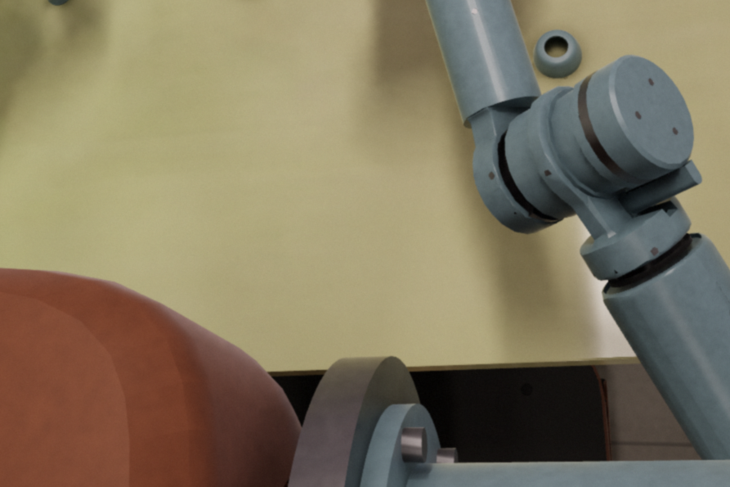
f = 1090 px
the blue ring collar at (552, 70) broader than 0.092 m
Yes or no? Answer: no
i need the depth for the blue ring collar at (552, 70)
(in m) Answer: 0.830 m
